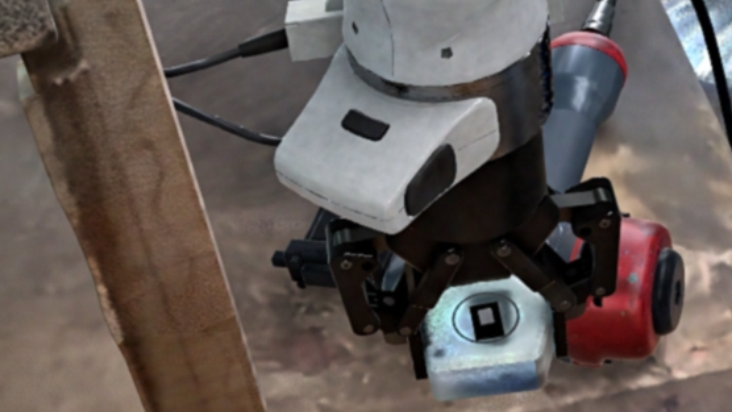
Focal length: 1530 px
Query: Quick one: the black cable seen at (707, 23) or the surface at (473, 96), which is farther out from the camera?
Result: The black cable seen at (707, 23)
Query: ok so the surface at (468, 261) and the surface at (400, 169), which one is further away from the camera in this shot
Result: The surface at (468, 261)
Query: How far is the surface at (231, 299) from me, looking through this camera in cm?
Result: Around 66.8 centimeters
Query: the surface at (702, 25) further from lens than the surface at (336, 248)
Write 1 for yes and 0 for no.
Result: 1
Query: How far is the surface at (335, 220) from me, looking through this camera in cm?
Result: Around 74.0 centimeters
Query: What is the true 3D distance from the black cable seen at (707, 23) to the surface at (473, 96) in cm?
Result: Around 74.2 centimeters
